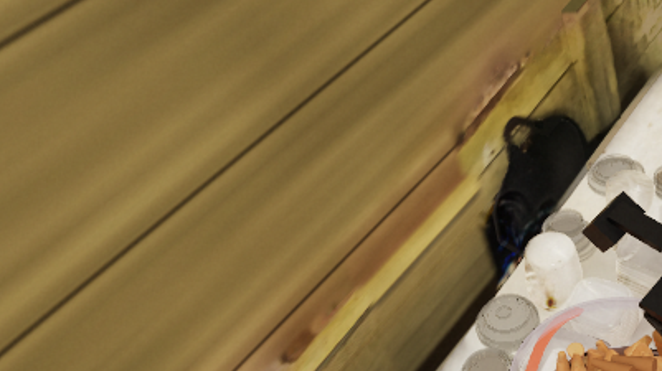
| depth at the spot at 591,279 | 83.6 centimeters. |
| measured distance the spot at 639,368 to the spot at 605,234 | 16.7 centimeters. |
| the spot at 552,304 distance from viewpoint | 87.4 centimeters. |
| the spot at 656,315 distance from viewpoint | 48.6 centimeters. |
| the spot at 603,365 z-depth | 62.7 centimeters. |
